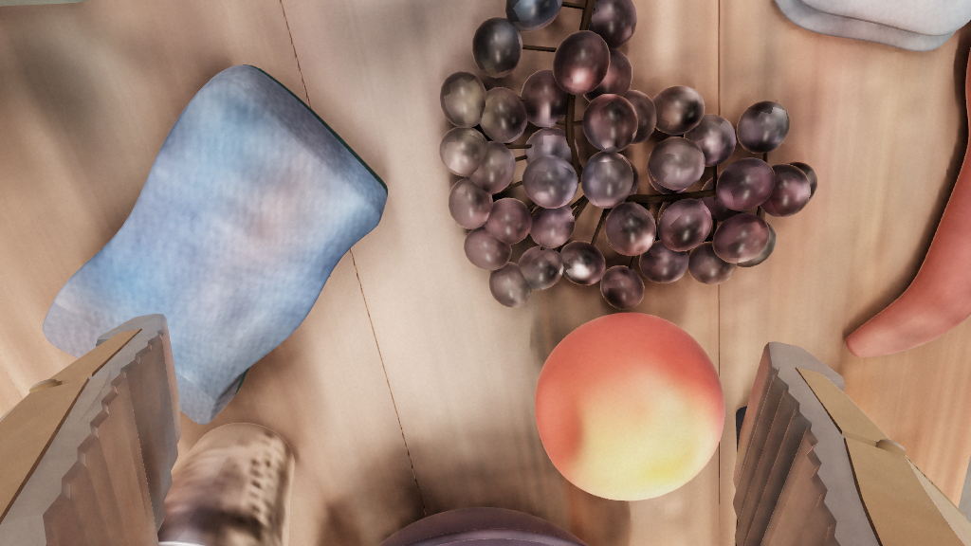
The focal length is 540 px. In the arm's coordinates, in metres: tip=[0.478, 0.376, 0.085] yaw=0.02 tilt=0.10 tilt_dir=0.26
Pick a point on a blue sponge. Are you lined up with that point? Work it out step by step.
Blue sponge: at (248, 258)
Where the gripper would land: (450, 216)
Offset right in the image ≈ -0.069 m
Offset up in the image ≈ -0.004 m
Image right, in the arm's axes = (cos(yaw), sin(yaw)) = (cos(0.02), sin(0.02)) = (1.000, 0.020)
Image up, in the arm's axes = (-sin(yaw), cos(yaw)) = (-0.020, 1.000)
Move = offset right × image right + offset up × image up = -0.069 × (1.000, 0.020) + (-0.004) × (-0.020, 1.000) = (-0.069, -0.005) m
New position = tip + move = (0.478, 0.376) + (-0.069, -0.005) = (0.409, 0.371) m
Length of the move = √((-0.069)² + (-0.005)²) = 0.069 m
Lined up (within 0.02 m)? 0.069 ≥ 0.02, so no
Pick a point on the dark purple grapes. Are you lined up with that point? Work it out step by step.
Dark purple grapes: at (606, 175)
Where the gripper would land: (450, 216)
Offset right in the image ≈ 0.052 m
Offset up in the image ≈ 0.022 m
Image right, in the arm's axes = (cos(yaw), sin(yaw)) = (cos(0.02), sin(0.02)) = (1.000, 0.020)
Image up, in the arm's axes = (-sin(yaw), cos(yaw)) = (-0.020, 1.000)
Move = offset right × image right + offset up × image up = 0.052 × (1.000, 0.020) + 0.022 × (-0.020, 1.000) = (0.052, 0.023) m
New position = tip + move = (0.478, 0.376) + (0.052, 0.023) = (0.530, 0.399) m
Length of the move = √(0.052² + 0.023²) = 0.057 m
Lined up (within 0.02 m)? 0.057 ≥ 0.02, so no
